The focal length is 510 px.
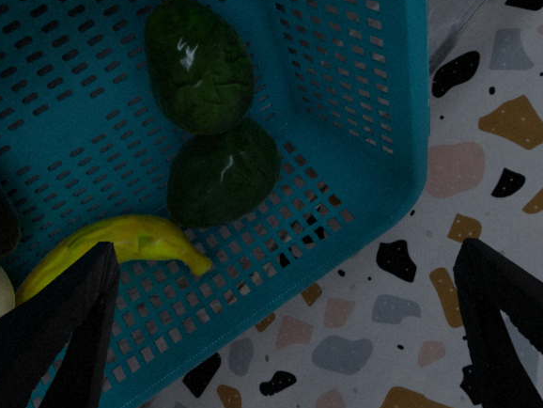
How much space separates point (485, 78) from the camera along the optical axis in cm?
45.0

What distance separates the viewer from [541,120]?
0.41 m

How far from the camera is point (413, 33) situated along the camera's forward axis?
23.6cm

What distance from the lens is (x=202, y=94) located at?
0.26m

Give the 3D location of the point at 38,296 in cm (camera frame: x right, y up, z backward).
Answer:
(-5.3, -2.1, -11.5)

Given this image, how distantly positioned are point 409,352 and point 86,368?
1.162 feet

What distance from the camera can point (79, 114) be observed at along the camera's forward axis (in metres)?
0.29

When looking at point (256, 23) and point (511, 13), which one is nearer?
point (256, 23)

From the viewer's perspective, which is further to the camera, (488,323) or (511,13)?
(511,13)

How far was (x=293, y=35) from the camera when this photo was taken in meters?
0.30

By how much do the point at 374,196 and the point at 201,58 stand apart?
156 millimetres

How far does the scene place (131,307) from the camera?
339 millimetres

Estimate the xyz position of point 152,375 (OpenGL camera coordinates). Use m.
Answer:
(-0.074, -0.107, -0.319)

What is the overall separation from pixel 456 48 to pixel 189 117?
31.1 cm

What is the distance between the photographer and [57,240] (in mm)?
338

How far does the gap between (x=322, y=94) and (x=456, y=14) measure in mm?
162

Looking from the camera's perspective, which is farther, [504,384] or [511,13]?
[511,13]
